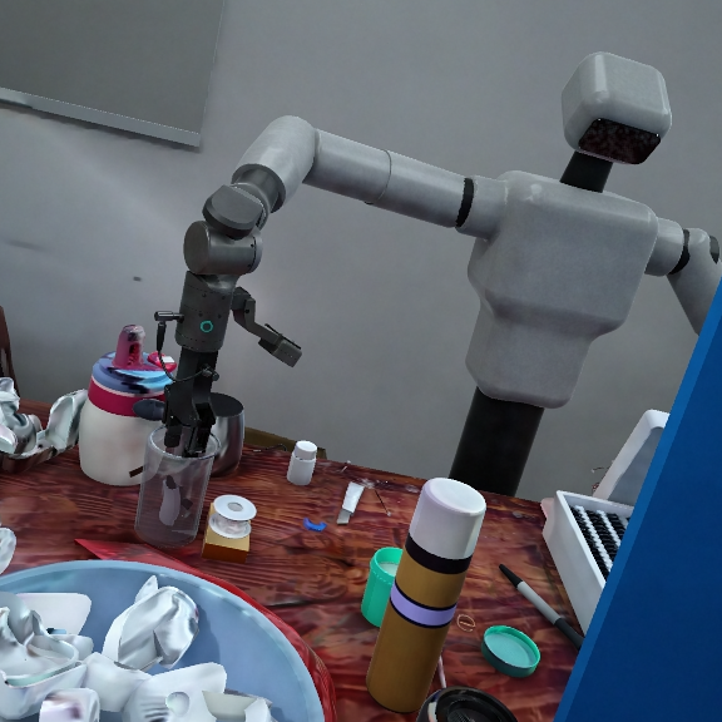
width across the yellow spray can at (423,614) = 6.4 cm
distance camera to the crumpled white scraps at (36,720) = 52.5 cm
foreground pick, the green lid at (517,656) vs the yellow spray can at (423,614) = the yellow spray can
